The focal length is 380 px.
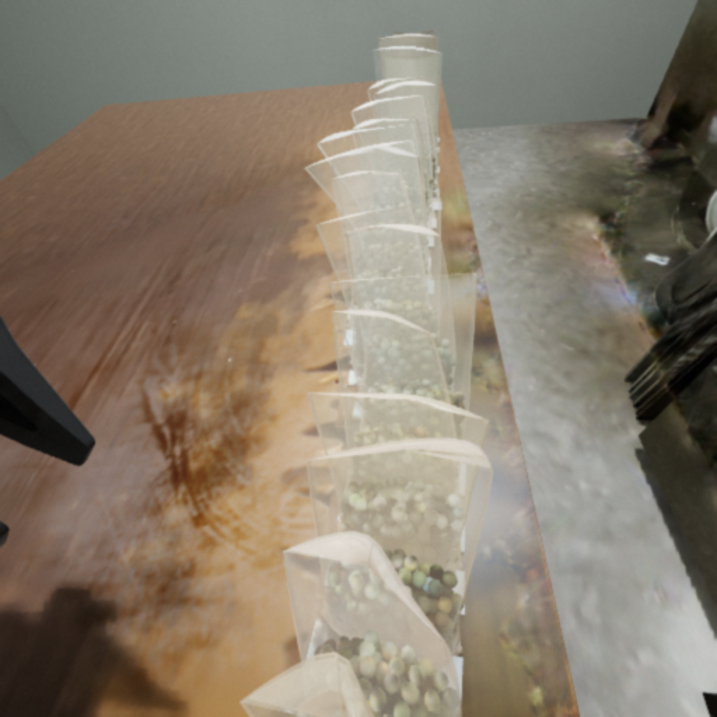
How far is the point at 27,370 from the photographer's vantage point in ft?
0.329

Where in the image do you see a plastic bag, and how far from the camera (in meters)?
[322, 172], 0.318 meters

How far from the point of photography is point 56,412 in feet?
0.338

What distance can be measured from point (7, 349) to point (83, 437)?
29 mm

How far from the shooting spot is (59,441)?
10.9 centimetres

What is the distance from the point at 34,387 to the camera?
10.1 cm

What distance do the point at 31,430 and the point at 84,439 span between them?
17 mm

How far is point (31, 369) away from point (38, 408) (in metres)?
0.011

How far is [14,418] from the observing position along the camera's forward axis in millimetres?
111

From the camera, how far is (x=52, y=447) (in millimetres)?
112

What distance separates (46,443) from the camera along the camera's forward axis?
11.1cm

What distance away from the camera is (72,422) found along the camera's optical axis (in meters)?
0.106

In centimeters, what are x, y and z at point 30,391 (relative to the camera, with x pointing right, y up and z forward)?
(-8.6, -0.9, 9.9)

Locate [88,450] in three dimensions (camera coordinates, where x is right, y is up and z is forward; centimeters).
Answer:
(-7.7, -2.6, 10.8)
